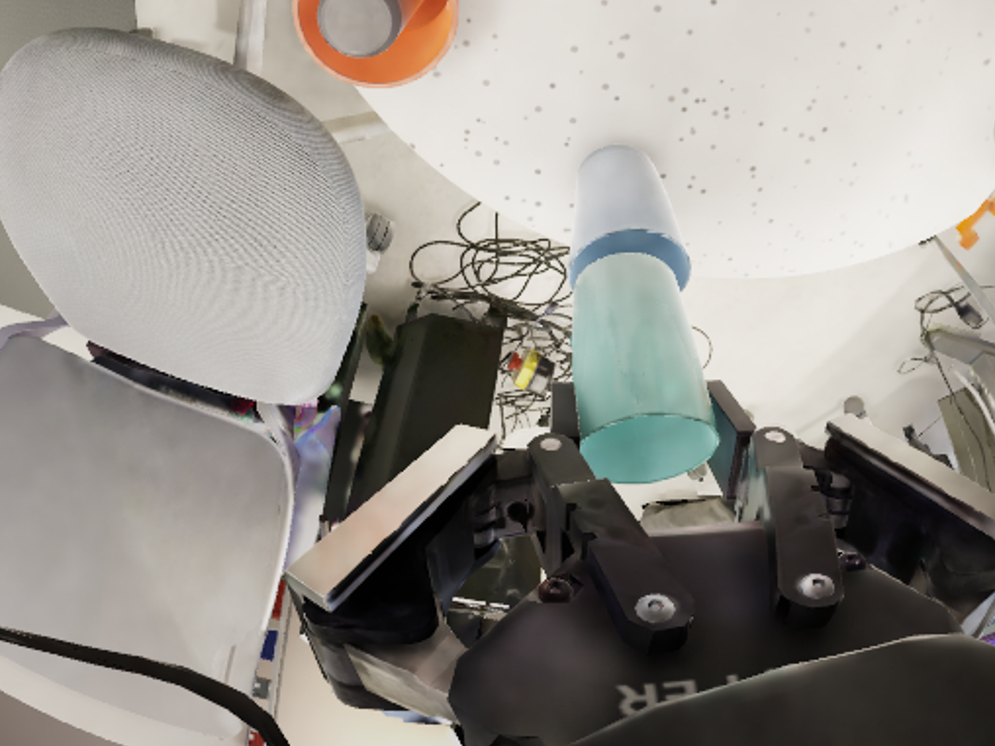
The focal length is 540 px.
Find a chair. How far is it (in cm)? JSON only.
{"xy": [247, 208], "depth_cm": 37.9}
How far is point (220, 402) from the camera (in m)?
0.714
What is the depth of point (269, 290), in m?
0.440
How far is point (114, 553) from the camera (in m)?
0.439
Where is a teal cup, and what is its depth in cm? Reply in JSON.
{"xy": [661, 439], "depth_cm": 17.1}
